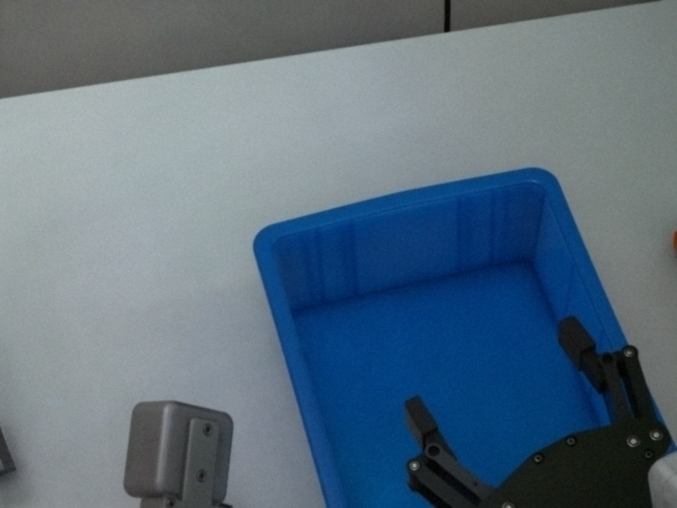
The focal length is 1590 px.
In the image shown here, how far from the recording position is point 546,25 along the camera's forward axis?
1094 millimetres

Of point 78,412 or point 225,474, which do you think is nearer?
point 225,474

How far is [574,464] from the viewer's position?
65.6 centimetres

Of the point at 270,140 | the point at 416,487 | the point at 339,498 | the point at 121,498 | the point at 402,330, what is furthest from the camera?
the point at 270,140

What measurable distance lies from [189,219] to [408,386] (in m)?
0.187

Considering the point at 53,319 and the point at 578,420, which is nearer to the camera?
the point at 578,420

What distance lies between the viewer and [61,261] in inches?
38.67

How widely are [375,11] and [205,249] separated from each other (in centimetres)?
21.5

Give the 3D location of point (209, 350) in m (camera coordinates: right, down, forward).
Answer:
(-0.076, 0.057, 0.937)

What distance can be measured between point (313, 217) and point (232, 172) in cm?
13.5

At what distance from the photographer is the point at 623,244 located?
97.5 centimetres

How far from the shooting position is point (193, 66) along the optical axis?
1.089 metres

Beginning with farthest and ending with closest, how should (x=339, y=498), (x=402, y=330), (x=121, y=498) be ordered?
(x=402, y=330)
(x=121, y=498)
(x=339, y=498)

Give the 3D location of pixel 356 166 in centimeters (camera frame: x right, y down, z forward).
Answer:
(1.2, -5.6, 102.1)

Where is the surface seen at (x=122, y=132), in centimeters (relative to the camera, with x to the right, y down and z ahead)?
(-14.2, -8.0, 104.7)

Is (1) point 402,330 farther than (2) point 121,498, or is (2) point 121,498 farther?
(1) point 402,330

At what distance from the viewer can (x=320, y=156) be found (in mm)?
1028

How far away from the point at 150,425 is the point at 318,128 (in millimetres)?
396

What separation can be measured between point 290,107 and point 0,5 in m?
0.198

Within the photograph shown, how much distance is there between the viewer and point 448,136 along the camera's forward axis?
1035mm

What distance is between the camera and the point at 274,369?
0.927 metres

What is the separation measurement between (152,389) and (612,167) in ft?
1.065

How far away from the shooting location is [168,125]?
1.049 meters
